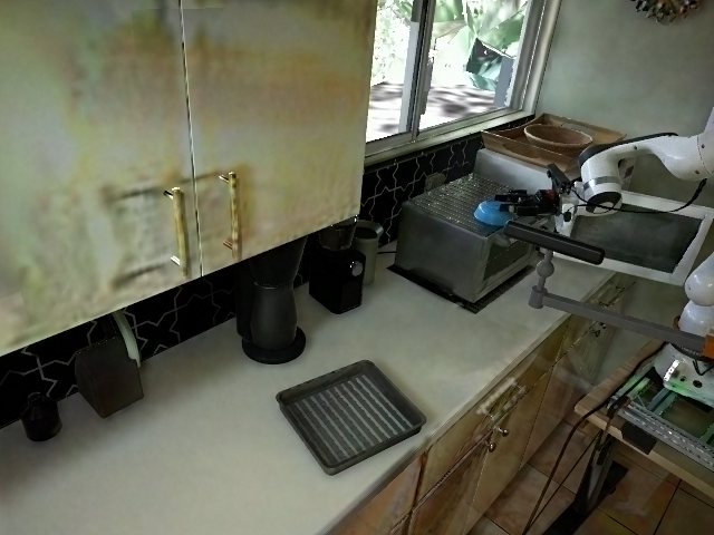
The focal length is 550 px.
Question: How far does the spot at (x=656, y=291) lie from the point of view of this shot?
a. 13.8 feet b. 7.8 feet
Answer: b.

Question: Which one's nearer, the coffee maker at (x=269, y=265) or the coffee grinder at (x=329, y=278)?
a. the coffee grinder b. the coffee maker
Answer: b.

Question: Depth check: is the silver toaster oven at (x=431, y=252) in front of the dark grey baking tray at (x=343, y=426) from the camera's point of view?
a. No b. Yes
Answer: a.

Question: please estimate depth for the blue bowl at (x=491, y=215)
a. 36.5 feet b. 19.1 feet c. 5.2 feet d. 10.0 feet
Answer: c.

Question: Compute the depth of the spot at (x=71, y=99) in camera coordinates.
a. 1.3 feet b. 3.6 feet c. 2.1 feet d. 6.0 feet
Answer: c.

